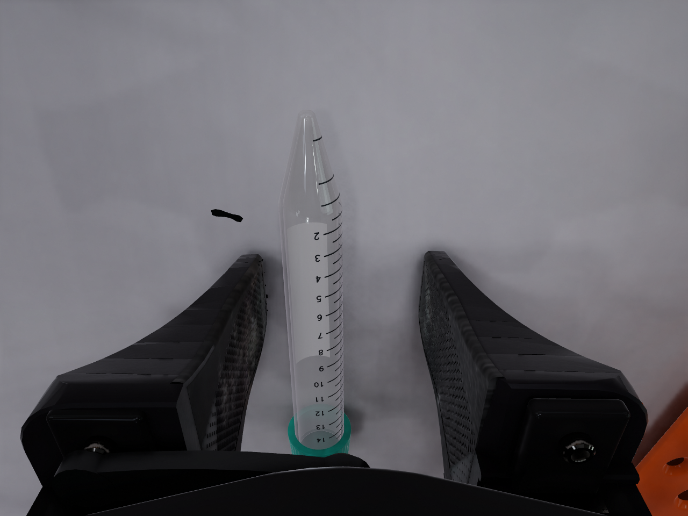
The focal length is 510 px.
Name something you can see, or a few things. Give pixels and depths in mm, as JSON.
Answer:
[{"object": "test tube", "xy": [316, 205], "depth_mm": 120}]

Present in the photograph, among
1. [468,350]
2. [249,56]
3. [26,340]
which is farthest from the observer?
[26,340]

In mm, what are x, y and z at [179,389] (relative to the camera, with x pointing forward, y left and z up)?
(75, 24, -19)

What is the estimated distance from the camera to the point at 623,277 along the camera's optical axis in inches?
5.95

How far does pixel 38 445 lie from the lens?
7.8 centimetres

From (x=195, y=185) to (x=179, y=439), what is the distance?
7.4cm

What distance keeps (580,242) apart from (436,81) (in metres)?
0.063

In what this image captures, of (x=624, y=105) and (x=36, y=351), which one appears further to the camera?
(x=36, y=351)

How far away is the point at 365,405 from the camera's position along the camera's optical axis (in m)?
0.183

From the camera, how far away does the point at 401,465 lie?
20.4cm

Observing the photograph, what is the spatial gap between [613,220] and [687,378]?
0.077 m

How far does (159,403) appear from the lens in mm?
73

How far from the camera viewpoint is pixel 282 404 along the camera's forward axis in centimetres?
18.3

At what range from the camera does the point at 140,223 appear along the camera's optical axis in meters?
0.140

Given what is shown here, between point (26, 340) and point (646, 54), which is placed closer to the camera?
point (646, 54)

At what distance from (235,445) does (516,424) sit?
0.064 metres

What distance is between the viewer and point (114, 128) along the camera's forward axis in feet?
0.410

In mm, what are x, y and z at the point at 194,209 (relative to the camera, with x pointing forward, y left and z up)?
(138, 40, 13)
